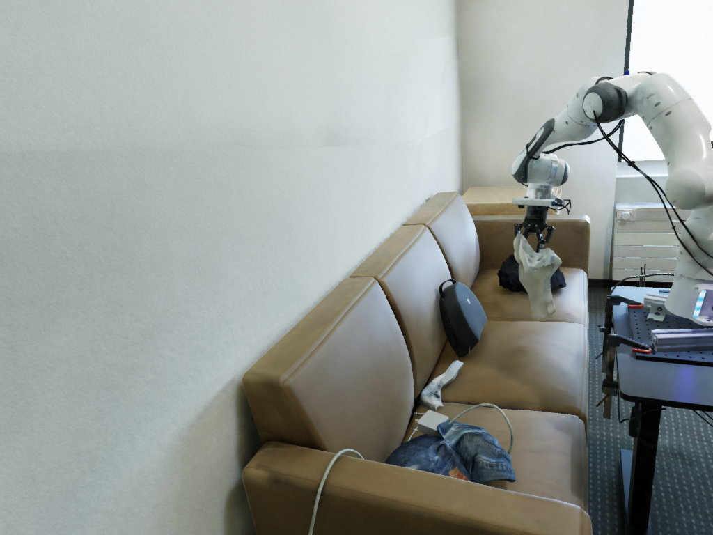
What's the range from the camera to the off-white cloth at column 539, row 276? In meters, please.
About 1.8 m

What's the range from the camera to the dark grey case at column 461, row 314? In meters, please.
About 1.8 m

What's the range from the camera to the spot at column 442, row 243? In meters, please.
About 2.1 m

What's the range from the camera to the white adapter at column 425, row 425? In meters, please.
About 1.4 m

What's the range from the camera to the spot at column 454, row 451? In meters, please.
About 1.3 m

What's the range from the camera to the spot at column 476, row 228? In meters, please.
About 2.6 m

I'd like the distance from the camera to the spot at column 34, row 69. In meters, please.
About 0.7 m

